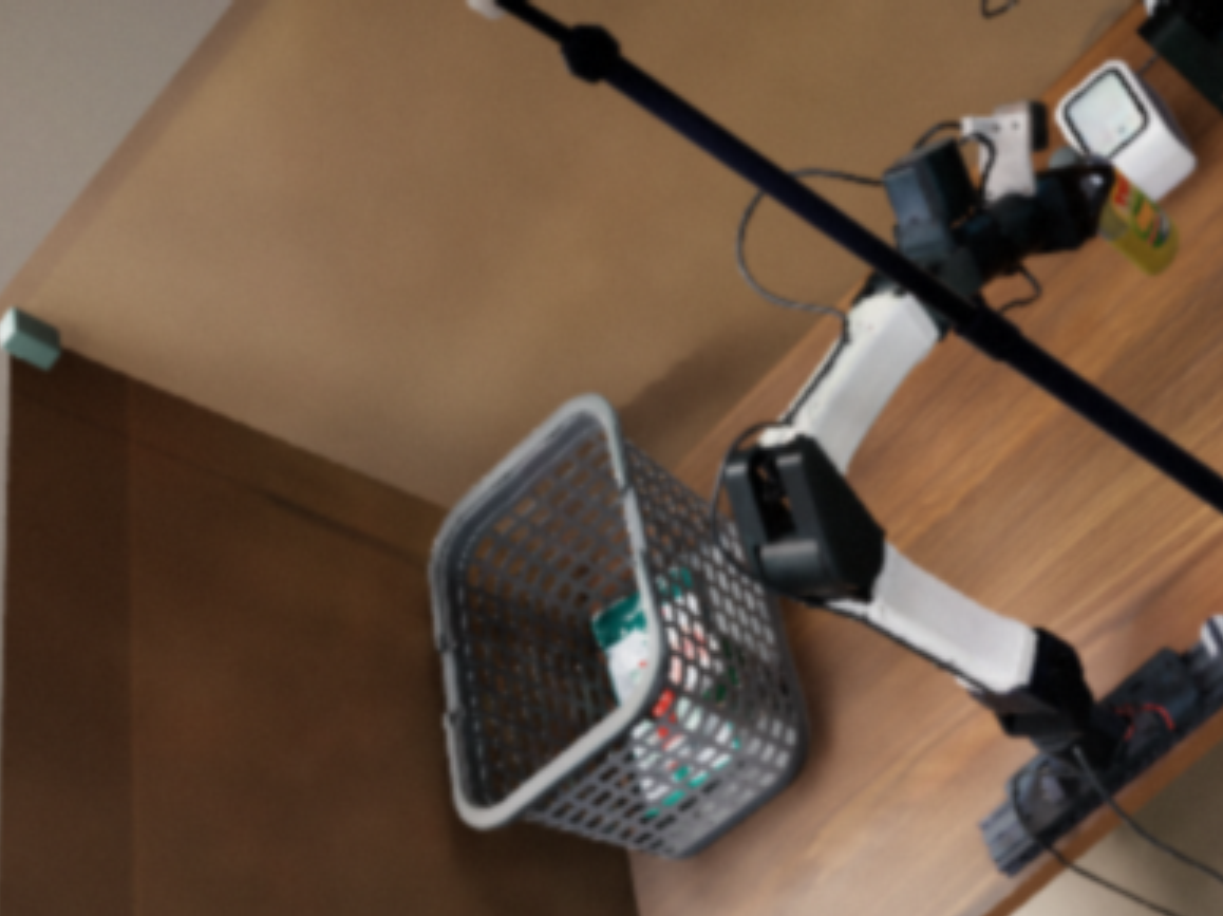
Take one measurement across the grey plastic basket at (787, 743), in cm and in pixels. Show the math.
Physical size ≈ 47.0 cm
Opposite edges: (466, 497), (716, 839)
Apparent size = √((716 − 466)² + (839 − 497)²) = 424 px
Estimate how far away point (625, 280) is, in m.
2.46
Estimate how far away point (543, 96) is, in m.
2.28
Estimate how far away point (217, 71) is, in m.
2.18
